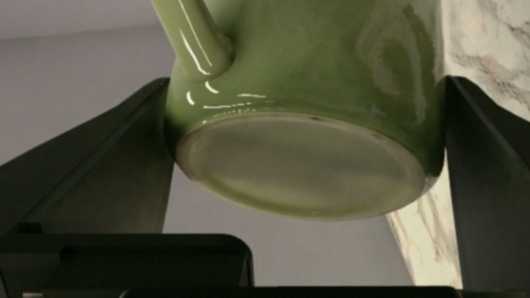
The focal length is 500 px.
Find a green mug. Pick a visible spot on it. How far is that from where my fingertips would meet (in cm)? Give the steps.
Where the fingertips would meet: pixel (310, 124), depth ≈ 16.3 cm
Green mug: pixel (312, 34), depth ≈ 12.1 cm
Forward = object depth - fingertip depth = 12.1 - 16.3 = -4.2 cm
Right of the fingertips ≈ 0.2 cm
Down from the fingertips ≈ -2.5 cm
Total distance = √(forward² + right² + down²) = √((-4.2)² + 0.2² + (-2.5)²) = 4.9 cm
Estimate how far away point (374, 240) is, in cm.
63.1
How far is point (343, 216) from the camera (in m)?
0.169
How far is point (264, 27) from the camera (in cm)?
12.5
